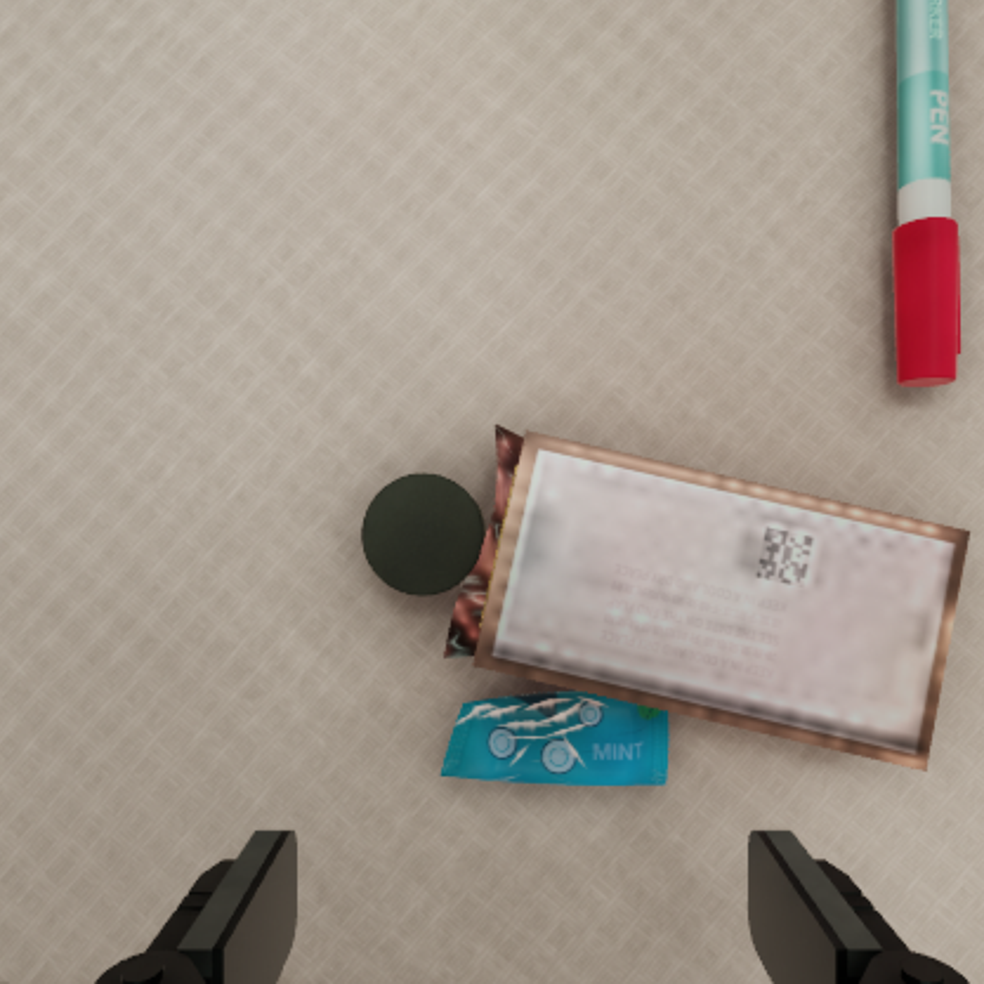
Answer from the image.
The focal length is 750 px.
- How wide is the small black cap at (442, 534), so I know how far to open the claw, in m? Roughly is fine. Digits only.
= 0.03
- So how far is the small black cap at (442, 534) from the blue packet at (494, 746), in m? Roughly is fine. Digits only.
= 0.06
